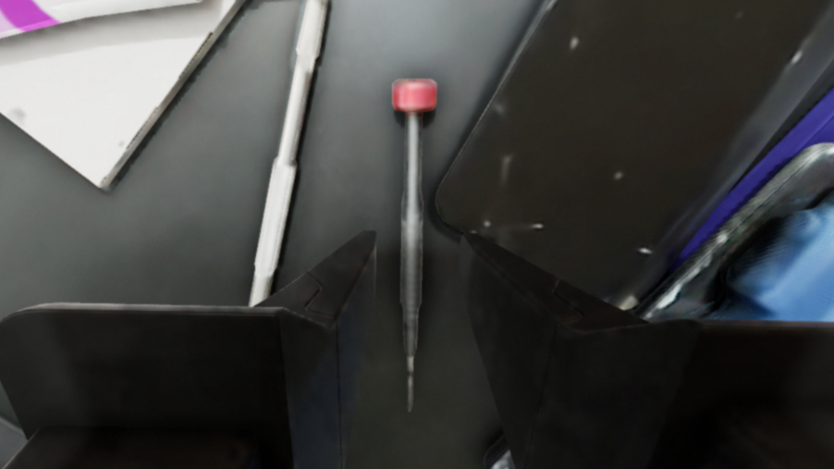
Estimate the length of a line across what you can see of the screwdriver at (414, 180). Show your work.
Physical size ≈ 9.7 cm
Opposite edges: (414, 78), (414, 353)
Size in the image = 353 − 78 = 275 px
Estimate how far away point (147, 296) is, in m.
0.144
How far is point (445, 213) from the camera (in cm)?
13.2
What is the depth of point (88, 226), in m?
0.139
